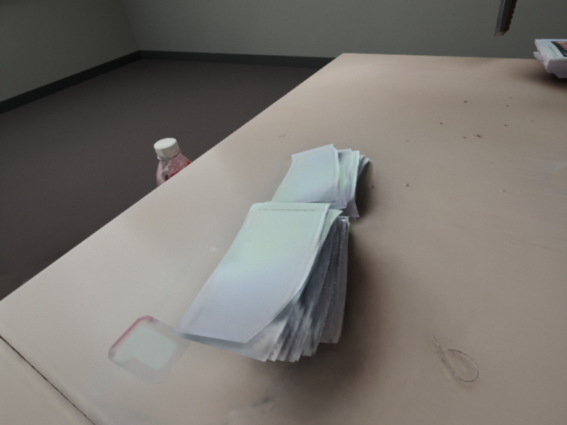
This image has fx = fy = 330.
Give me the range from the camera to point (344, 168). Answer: Maybe 9.5 inches.
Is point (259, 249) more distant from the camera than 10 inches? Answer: No.
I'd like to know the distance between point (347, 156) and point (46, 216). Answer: That's roughly 70.8 inches.
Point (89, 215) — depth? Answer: The depth is 61.9 inches.
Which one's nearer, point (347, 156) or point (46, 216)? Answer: Point (347, 156) is in front.
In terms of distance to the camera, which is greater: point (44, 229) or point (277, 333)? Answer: That's point (44, 229).
